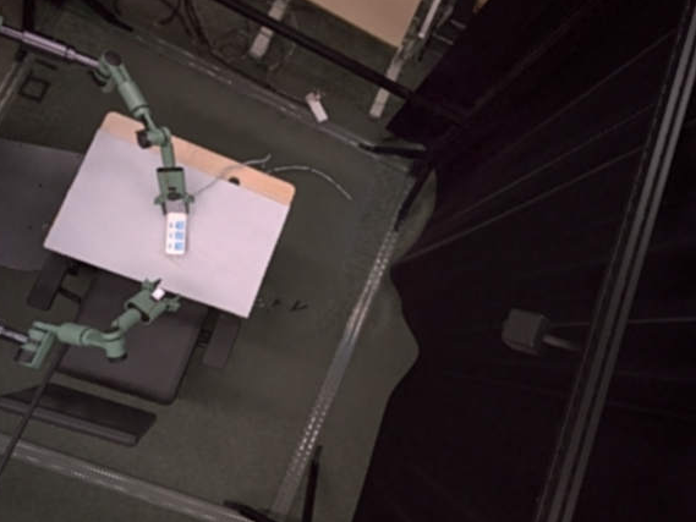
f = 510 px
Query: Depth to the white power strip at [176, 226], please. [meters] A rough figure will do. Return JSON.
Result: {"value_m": 2.0}
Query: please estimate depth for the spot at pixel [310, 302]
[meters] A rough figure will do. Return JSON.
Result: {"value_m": 2.8}
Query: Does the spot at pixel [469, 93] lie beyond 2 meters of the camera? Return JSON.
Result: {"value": true}
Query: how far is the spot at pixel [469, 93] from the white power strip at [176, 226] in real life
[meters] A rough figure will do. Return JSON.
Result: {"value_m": 1.4}
